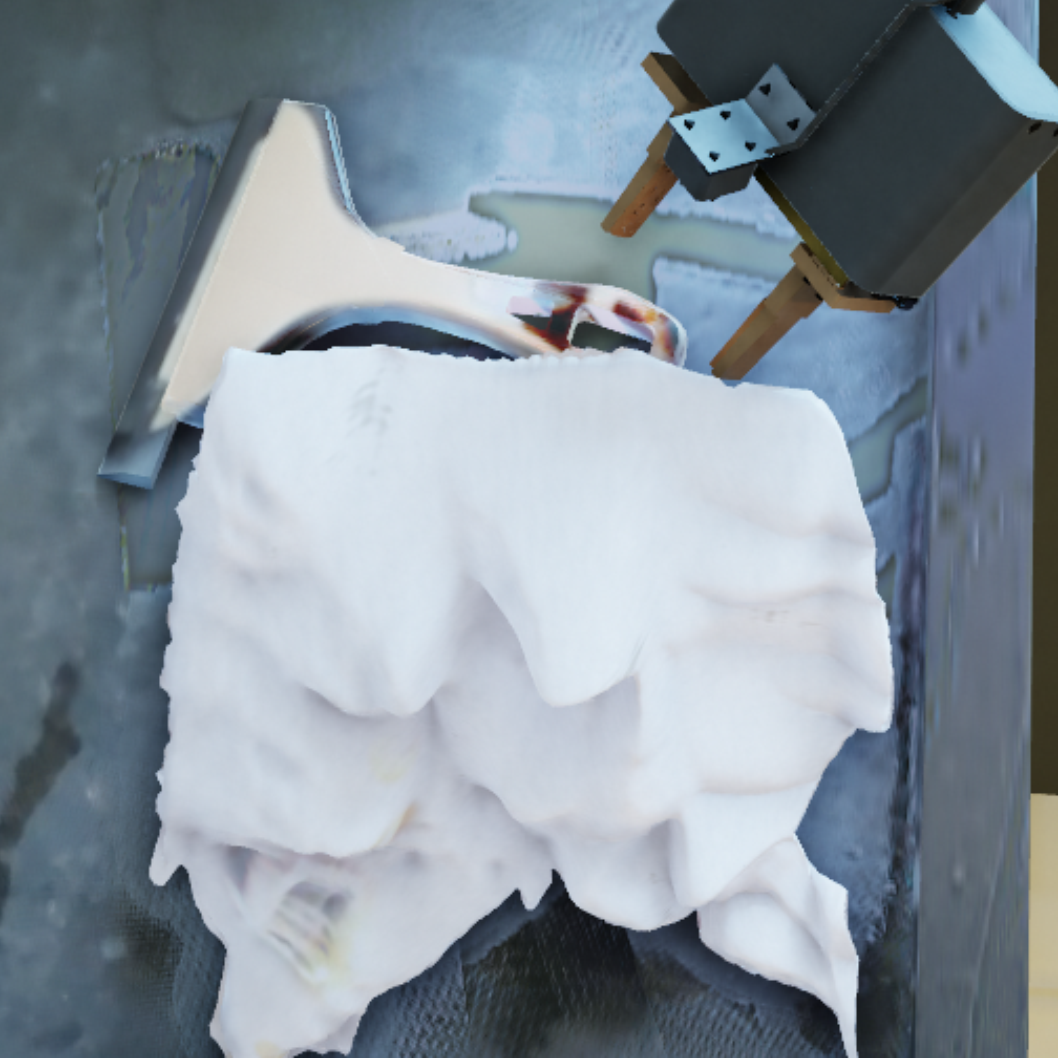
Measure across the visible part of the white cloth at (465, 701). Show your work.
True span ~ 24.2 cm
Edges: (170, 699), (894, 706)
Apparent span = sqrt((894 - 170)**2 + (706 - 699)**2) = 724 px
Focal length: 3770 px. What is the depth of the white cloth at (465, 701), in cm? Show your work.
Distance = focal length * true span / apparent span = 3770 * 24.2 / 724 = 126.0 cm
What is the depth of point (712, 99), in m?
1.344
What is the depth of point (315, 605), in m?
1.256
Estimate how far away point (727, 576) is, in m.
1.274
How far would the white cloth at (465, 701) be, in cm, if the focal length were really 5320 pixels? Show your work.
Distance = focal length * true span / apparent span = 5320 * 24.2 / 724 = 177.8 cm
